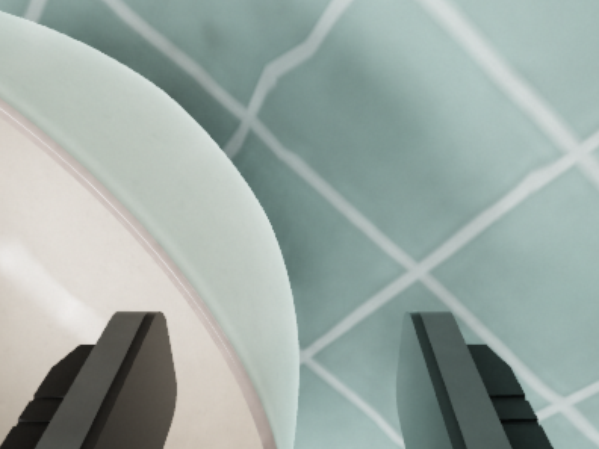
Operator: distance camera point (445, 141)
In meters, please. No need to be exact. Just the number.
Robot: 0.09
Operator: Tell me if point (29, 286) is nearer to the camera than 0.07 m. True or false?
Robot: False.
